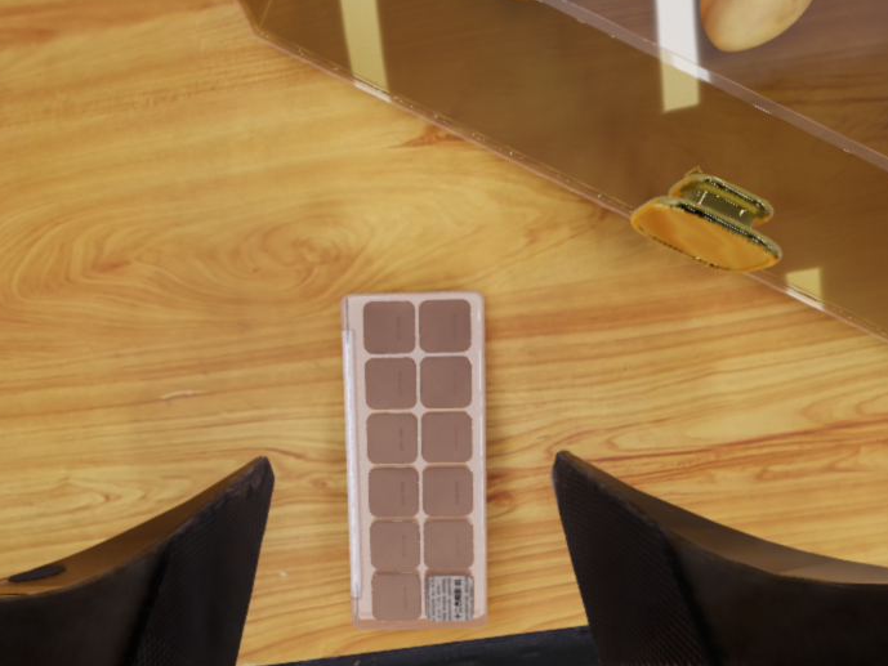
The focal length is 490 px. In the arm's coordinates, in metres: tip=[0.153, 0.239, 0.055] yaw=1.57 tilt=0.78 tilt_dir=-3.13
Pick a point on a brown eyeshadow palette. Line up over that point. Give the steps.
Brown eyeshadow palette: at (401, 371)
Going straight down, the gripper lands at: (413, 427)
Error right in the picture ≈ -0.004 m
Error up in the picture ≈ 0.020 m
Picture right, in the arm's axes = (cos(yaw), sin(yaw)) = (cos(1.57), sin(1.57)) = (0.001, 1.000)
Picture up, in the arm's axes = (-sin(yaw), cos(yaw)) = (-1.000, 0.001)
Move = error right × picture right + error up × picture up = -0.004 × (0.001, 1.000) + 0.020 × (-1.000, 0.001) = (-0.020, -0.004) m
New position = tip + move = (0.153, 0.239) + (-0.020, -0.004) = (0.133, 0.235) m
Length of the move = √((-0.020)² + (-0.004)²) = 0.02040 m
Already lined up (within 0.02 m)? 0.02040 ≥ 0.02, so no
